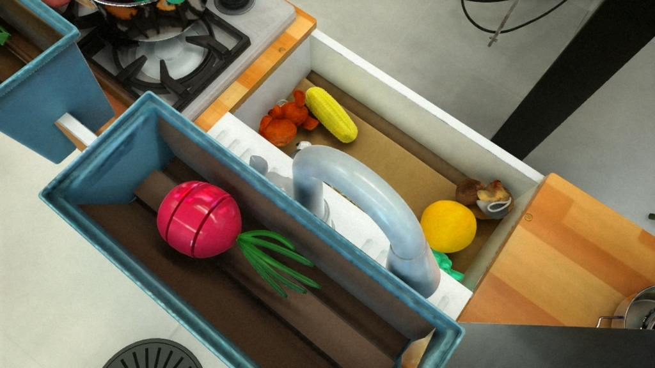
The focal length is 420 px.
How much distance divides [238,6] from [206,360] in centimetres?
74.0

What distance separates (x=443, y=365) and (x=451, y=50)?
1.12m

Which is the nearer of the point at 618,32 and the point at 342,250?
the point at 342,250

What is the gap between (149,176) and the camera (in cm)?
33.2

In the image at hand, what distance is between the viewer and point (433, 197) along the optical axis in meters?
0.55

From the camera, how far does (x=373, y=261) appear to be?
0.26m

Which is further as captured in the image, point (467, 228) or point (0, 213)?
point (0, 213)

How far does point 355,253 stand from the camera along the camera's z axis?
263 mm

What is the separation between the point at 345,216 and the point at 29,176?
984mm

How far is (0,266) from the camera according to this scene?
981 mm

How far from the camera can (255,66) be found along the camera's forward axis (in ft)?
1.65

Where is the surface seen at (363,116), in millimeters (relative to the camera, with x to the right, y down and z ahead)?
(50, -93, 583)

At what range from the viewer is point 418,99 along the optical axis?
19.85 inches

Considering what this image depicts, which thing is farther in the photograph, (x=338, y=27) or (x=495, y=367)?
(x=338, y=27)

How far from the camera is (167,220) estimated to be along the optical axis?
0.872 feet

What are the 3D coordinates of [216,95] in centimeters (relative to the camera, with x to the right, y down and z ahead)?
(-12.6, -10.1, 48.2)

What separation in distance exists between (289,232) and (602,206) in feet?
1.17
